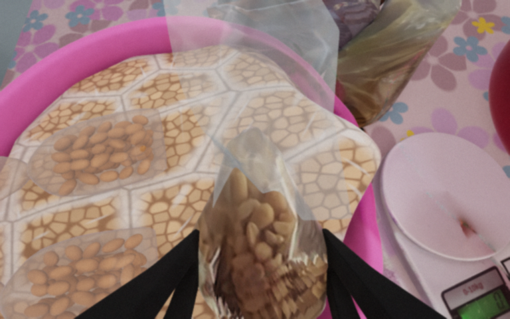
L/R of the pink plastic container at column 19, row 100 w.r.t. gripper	left
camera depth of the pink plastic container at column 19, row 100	18.9 cm
